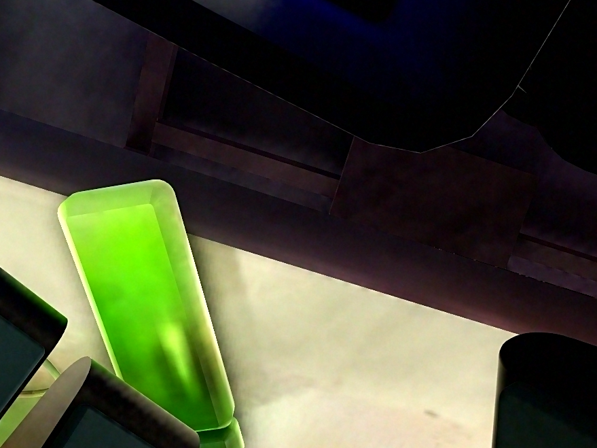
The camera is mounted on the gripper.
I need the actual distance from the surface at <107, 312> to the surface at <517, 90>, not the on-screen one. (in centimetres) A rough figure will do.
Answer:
approximately 61 cm
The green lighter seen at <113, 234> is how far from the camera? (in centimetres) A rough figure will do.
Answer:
approximately 14 cm
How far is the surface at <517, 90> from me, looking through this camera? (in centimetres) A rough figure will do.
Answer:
approximately 65 cm
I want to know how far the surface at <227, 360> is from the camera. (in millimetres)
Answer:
approximately 161 mm
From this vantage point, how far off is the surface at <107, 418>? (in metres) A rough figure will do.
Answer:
approximately 0.09 m
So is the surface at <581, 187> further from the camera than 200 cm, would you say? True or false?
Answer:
false
